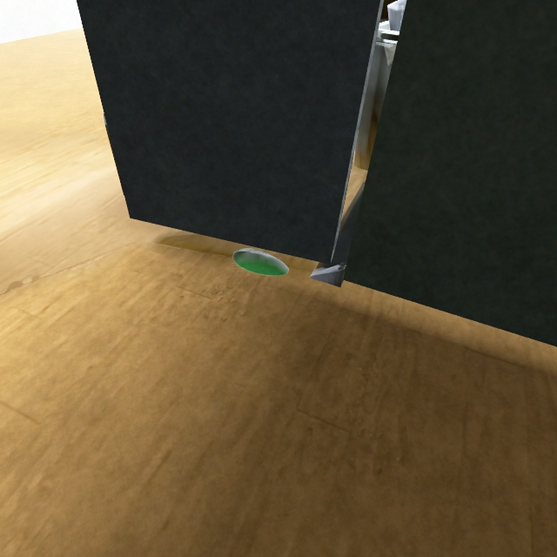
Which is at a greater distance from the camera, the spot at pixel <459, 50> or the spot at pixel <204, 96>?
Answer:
Measured from the camera, the farther of the spot at pixel <459, 50> and the spot at pixel <204, 96> is the spot at pixel <204, 96>.
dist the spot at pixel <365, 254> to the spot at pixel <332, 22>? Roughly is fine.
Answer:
Straight-line distance, the spot at pixel <365, 254> to the spot at pixel <332, 22>: 44 cm.
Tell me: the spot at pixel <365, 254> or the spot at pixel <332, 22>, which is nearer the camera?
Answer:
From the camera's viewpoint, the closer of the spot at pixel <365, 254> and the spot at pixel <332, 22> is the spot at pixel <332, 22>.
